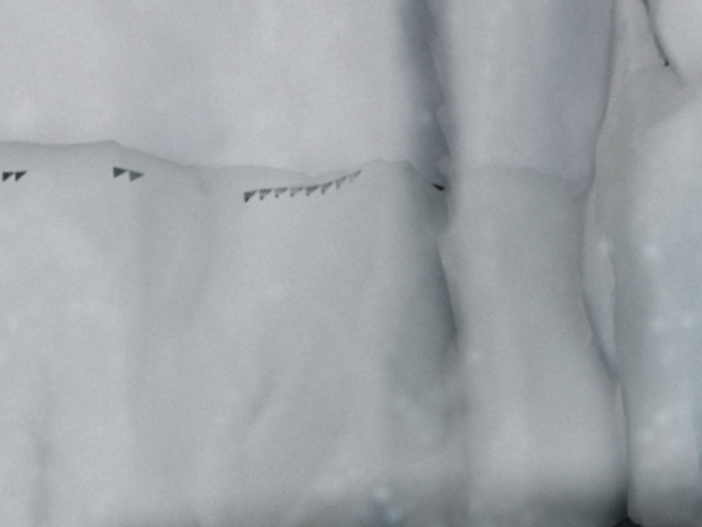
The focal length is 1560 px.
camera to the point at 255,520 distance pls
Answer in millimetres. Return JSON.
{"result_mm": 159}

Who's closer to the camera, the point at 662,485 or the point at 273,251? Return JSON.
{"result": "point at 662,485"}

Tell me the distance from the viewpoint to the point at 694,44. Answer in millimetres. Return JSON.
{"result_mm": 149}

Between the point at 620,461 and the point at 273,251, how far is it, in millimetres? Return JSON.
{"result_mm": 46}

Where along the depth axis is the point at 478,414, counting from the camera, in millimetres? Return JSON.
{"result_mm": 155}

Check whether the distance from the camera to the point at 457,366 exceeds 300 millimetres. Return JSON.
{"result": false}

